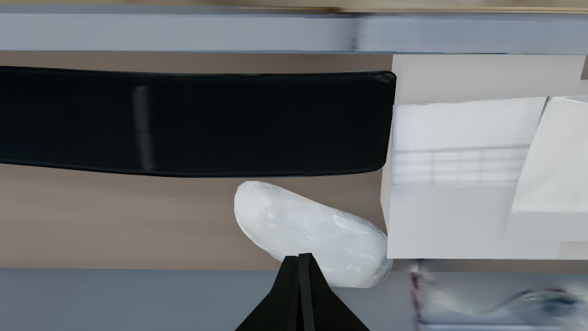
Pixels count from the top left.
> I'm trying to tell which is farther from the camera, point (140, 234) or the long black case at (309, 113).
point (140, 234)
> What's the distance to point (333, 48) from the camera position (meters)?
0.161m
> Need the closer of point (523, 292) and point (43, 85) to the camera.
point (43, 85)
